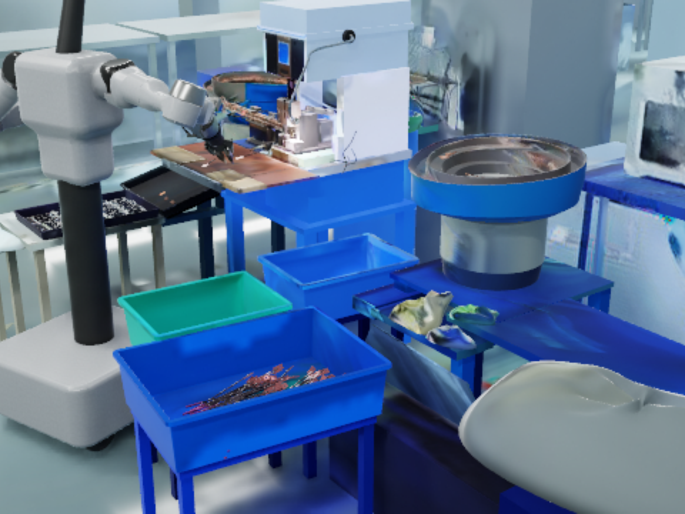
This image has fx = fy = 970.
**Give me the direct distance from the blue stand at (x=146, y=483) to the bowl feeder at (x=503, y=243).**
1.18 meters.

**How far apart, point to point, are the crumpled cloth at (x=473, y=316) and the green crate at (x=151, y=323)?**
0.94 meters.

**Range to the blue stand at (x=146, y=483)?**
2.59 meters.

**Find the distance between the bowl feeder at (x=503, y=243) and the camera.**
2.73 meters.

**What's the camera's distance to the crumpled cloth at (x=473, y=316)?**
2.59 meters.

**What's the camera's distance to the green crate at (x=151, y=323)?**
2.84 meters.

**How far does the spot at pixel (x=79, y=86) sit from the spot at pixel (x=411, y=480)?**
1.42 meters.

